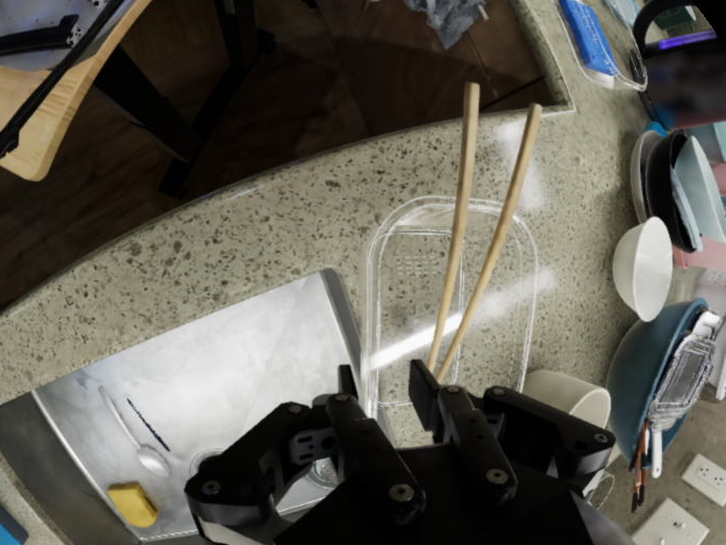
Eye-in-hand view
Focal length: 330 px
[request] Would you need to slide right to line up with the chopstick at pixel <514, 194>?
[reply] Yes
[request] Could you work out the full three-part move from my fingertips to the white bowl at pixel <647, 246>?
[reply] Right by 40.6 cm; up by 8.8 cm; forward by 12.8 cm
[request] What do the fingertips have to move, sideways, up/down and forward/back, to reach point <535, 192>?
[reply] Right by 18.7 cm; up by 12.7 cm; forward by 12.9 cm
[request] Looking through the gripper camera, what's the vertical distance between the gripper's aim line and point <581, 126>?
[reply] Up by 22.4 cm
[request] wrist view, fingers at the chopstick at pixel <514, 194>, up or down?
[reply] Up
[request] Point <183, 268> — left of the gripper or not?
[reply] Yes
[request] What is the projected distance from the fingertips to the chopstick at pixel <514, 194> along the approach direction?
[reply] 2.2 cm
